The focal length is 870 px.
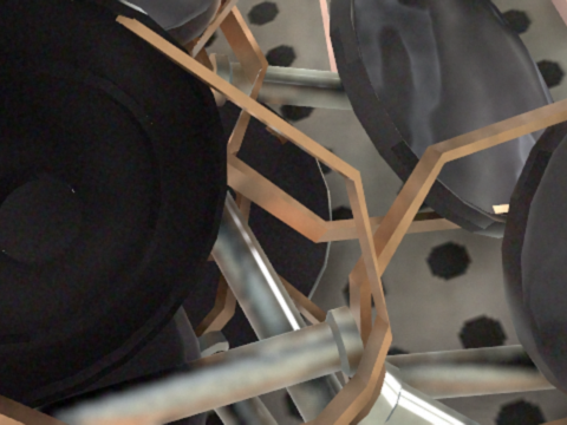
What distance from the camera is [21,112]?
0.120 meters

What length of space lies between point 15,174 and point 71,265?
0.019 metres

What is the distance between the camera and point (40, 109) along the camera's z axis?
12.1 centimetres

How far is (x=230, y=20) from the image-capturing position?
0.193m

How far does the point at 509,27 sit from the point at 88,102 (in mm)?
119

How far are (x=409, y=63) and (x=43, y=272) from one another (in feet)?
0.275

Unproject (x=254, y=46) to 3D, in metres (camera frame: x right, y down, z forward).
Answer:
(-0.006, -0.036, 0.188)

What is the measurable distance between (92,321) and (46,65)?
4.3 cm

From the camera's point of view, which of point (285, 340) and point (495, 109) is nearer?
point (285, 340)

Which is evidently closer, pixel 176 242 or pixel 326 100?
pixel 176 242

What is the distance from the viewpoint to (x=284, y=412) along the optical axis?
18.8cm

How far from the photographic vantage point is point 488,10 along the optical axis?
0.672ft

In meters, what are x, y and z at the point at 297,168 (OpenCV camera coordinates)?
(0.003, -0.010, 0.202)

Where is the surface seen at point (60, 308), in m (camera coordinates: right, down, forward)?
(-0.035, 0.015, 0.136)

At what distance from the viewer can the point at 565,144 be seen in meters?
0.141

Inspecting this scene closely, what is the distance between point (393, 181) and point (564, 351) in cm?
7.3

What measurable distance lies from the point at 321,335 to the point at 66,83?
0.189ft

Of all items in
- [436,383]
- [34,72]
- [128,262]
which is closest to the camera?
[34,72]

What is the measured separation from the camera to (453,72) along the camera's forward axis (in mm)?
182

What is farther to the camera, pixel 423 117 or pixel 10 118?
pixel 423 117

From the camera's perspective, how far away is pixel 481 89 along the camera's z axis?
187mm

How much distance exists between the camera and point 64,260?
0.436 ft

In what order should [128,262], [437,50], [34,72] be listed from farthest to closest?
1. [437,50]
2. [128,262]
3. [34,72]
